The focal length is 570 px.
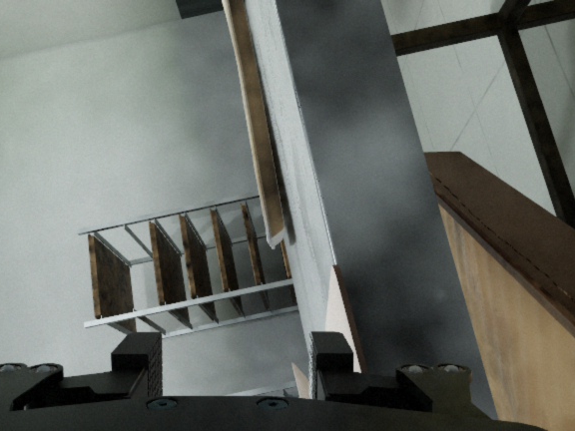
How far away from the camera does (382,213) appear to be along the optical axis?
0.700 feet

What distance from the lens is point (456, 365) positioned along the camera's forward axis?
0.114 metres

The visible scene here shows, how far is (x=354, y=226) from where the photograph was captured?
0.696 feet

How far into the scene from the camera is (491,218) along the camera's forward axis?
72.0 cm

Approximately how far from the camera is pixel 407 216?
213 millimetres

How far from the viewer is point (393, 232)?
21.2 centimetres

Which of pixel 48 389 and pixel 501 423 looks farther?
pixel 48 389

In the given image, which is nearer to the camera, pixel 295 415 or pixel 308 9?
pixel 295 415

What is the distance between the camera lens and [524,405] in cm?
71.7

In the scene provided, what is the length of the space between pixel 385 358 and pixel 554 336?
1.510 feet

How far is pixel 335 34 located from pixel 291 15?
0.020 meters

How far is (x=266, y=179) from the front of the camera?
538 mm

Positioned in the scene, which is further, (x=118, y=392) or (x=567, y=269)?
(x=567, y=269)

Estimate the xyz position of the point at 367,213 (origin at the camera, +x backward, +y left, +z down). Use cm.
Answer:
(-21.3, -3.0, -0.1)

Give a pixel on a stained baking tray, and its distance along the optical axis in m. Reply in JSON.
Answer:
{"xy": [275, 208], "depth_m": 0.537}

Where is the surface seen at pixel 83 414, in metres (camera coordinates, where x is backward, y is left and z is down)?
(-0.078, 0.028, 0.028)

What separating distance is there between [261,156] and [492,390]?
0.524 meters

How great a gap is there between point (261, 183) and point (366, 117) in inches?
12.41
